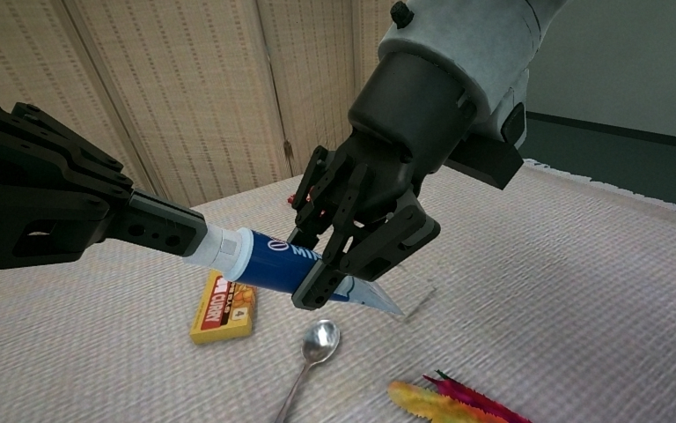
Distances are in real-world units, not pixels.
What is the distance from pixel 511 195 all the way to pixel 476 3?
524 millimetres

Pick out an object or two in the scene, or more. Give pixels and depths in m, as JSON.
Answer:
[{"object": "silver metal spoon", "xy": [316, 339], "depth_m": 0.343}, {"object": "toothpaste tube", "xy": [281, 266], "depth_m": 0.186}]

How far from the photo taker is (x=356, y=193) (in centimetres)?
18.2

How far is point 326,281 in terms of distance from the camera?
0.188 m

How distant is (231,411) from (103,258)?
16.26 inches

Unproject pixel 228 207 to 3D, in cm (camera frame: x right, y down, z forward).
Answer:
(-24.6, -0.9, 64.3)

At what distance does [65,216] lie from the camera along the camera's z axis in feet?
0.319

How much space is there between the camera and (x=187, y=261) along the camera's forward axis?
160 mm

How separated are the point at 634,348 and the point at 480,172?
29.3 centimetres

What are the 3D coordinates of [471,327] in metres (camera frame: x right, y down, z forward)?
(0.160, 0.138, 0.343)

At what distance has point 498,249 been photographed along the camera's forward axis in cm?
45.2

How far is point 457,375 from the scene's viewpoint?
298 mm

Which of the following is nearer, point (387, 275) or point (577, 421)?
point (577, 421)

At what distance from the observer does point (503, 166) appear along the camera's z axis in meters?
0.200

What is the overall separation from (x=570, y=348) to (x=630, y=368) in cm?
4.9

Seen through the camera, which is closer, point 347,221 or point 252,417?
point 347,221

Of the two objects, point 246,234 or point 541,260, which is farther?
point 541,260

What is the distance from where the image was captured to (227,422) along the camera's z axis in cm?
28.0
